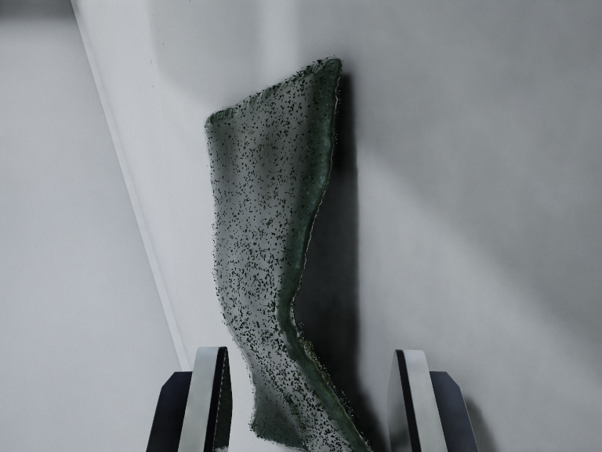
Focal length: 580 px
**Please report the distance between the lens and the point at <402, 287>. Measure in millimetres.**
Close to 156 millimetres.

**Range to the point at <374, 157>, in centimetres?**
15.7 centimetres, roughly.

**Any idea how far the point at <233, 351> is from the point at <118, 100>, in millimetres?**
Looks like 299 millimetres.

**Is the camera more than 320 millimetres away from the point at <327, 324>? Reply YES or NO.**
NO

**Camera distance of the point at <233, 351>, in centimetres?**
I'd estimate 31.9 centimetres.

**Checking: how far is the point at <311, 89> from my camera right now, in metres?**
It's about 0.161 metres away.

